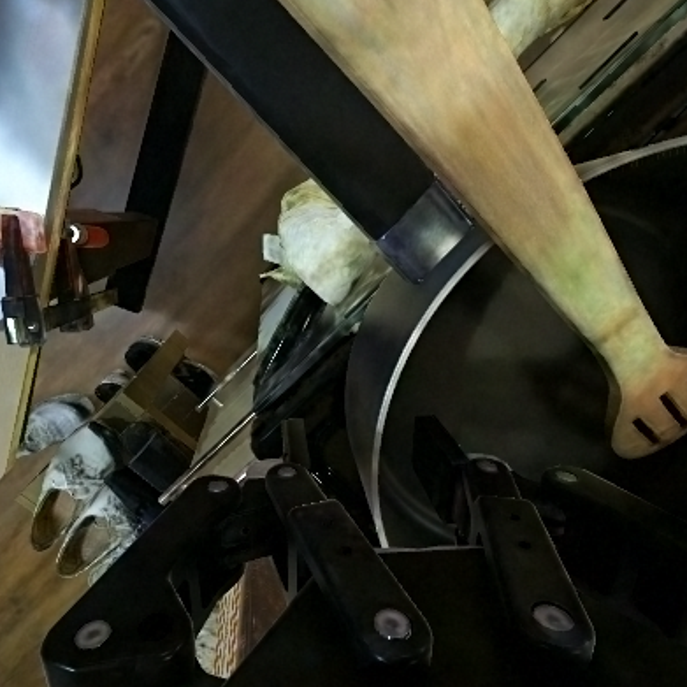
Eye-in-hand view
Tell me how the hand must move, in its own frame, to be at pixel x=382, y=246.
0.2 inches to the right; 2.7 inches up; 0.2 inches forward
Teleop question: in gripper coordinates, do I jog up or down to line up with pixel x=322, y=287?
up
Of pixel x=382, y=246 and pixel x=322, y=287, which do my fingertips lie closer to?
pixel x=382, y=246
